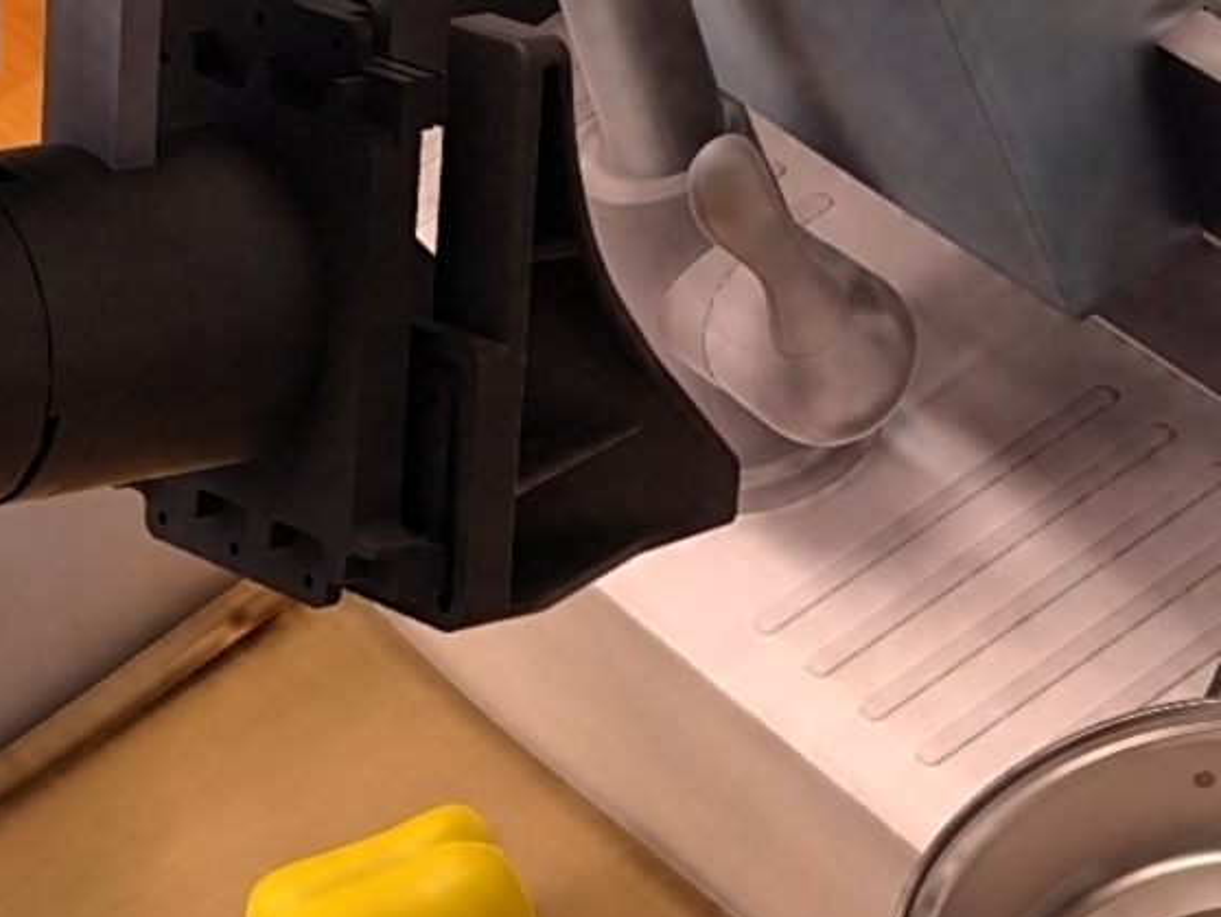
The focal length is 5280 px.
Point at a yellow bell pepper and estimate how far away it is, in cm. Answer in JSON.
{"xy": [432, 894], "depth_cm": 107.9}
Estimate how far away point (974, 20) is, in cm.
93.1
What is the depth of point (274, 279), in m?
0.854
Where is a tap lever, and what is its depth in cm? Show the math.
Position in the image: (854, 346)
Edge pixels: (709, 367), (833, 246)
Size in the image = √((833 − 709)² + (367 − 246)²) = 173 px
Actual size ≈ 3.3 cm
Distance = focal length × actual size / size in the image = 5280 × 3.3 / 173 = 100.7 cm
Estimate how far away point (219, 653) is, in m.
1.222
